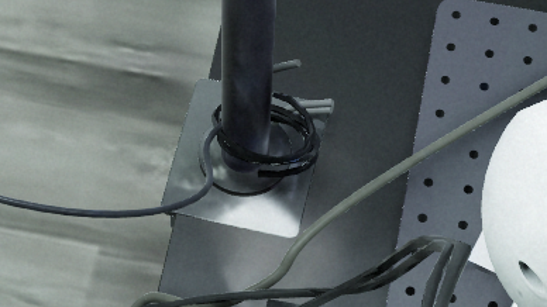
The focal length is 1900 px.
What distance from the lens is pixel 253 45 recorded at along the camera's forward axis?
3.484 feet

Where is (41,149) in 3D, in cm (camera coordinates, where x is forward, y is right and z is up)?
(216.2, -26.4, 0.4)

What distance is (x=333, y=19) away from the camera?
1259 millimetres

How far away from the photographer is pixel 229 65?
42.85 inches

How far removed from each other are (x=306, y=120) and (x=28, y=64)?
109.6 cm

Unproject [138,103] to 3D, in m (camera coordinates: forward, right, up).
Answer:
(2.194, -0.155, 0.058)

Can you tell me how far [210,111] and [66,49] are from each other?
1.03 metres

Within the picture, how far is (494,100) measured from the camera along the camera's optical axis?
1.22 m

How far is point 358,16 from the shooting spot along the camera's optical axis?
126.0 cm

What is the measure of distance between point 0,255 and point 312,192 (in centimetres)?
96.2

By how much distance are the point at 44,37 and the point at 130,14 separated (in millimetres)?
105

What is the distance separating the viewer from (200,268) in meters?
1.17

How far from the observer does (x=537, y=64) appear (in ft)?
4.04

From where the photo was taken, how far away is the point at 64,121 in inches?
85.83

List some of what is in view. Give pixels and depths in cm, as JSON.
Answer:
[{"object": "thick cord", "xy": [381, 179], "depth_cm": 114.3}]

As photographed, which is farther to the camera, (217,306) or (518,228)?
(217,306)
